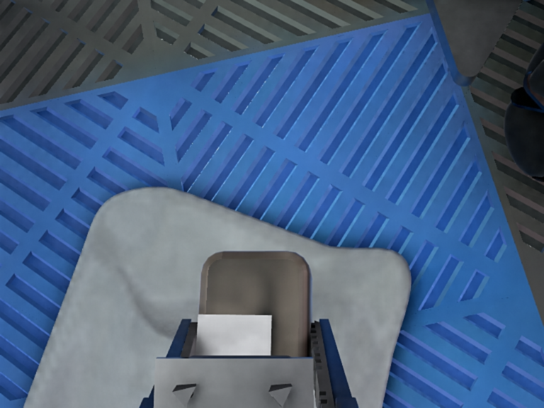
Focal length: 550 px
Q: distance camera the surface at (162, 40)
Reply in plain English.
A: Roughly 38.9cm.
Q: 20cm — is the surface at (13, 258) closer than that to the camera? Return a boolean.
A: false
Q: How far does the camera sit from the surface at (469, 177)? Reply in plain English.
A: It's 35.1cm away.
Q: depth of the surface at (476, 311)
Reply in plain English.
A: About 32.4cm.
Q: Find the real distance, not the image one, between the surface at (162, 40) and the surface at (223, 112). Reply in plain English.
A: Just about 7.4cm.
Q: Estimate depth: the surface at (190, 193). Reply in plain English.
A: The surface at (190, 193) sits about 35.7cm away.
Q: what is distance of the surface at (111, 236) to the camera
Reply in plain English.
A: Maybe 33.9cm.
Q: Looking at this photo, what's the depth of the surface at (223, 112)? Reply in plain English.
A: Roughly 37.1cm from the viewpoint.
